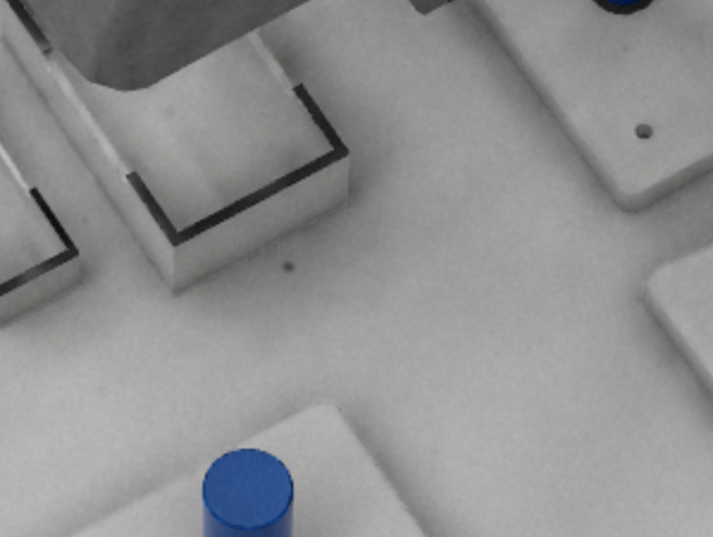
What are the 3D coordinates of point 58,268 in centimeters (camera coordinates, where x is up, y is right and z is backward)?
(0.0, -5.6, -104.0)

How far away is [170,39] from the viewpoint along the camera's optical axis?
951mm

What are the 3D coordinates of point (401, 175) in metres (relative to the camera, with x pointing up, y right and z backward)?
(0.018, 0.009, -1.064)

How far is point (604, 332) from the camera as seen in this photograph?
1049 millimetres

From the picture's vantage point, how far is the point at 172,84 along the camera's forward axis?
107.1 centimetres

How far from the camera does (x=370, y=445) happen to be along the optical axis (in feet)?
3.401

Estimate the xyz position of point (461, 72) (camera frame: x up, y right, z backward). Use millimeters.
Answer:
(38, 20, -1074)

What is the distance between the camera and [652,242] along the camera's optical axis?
1058 mm

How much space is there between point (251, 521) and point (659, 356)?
10.8 centimetres

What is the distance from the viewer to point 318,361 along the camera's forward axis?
1.045 meters

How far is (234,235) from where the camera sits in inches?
41.08

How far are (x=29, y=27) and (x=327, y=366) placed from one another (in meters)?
0.086

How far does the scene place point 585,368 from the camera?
3.429 ft

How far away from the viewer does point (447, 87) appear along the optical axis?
1.073m
